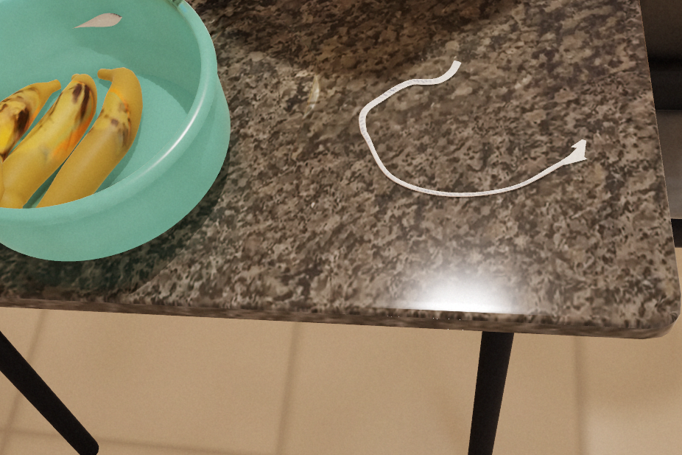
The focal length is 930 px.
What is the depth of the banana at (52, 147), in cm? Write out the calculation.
Actual size ≈ 3.8 cm
Endpoints: (30, 130), (66, 159)
Size in pixels = √((66 − 30)² + (159 − 130)²) = 46 px
Distance from the camera = focal length × actual size / size in pixels = 930 × 3.8 / 46 = 76.8 cm
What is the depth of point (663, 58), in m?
1.40
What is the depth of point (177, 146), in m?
0.70
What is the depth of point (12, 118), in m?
0.82
